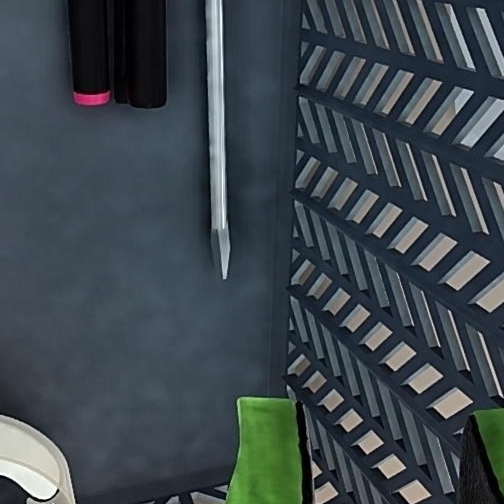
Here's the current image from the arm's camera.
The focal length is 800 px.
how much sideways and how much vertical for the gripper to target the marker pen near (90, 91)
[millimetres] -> left 67; up 40
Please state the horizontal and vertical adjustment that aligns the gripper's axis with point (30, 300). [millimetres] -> left 90; down 23
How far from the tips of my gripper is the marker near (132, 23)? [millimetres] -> 147
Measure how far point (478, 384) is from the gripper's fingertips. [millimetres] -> 73
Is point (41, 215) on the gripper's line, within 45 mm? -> Nope.
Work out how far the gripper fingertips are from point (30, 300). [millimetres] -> 160
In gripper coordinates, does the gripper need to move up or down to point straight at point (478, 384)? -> down
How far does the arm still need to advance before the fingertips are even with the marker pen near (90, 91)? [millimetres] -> 121
